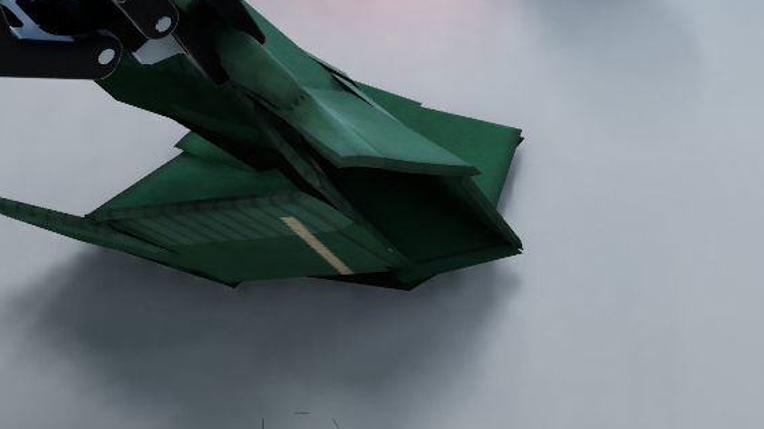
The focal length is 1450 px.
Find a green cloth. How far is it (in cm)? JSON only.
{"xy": [354, 156], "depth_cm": 44.1}
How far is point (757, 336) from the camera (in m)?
0.60
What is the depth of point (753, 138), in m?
0.71
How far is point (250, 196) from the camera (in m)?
0.46
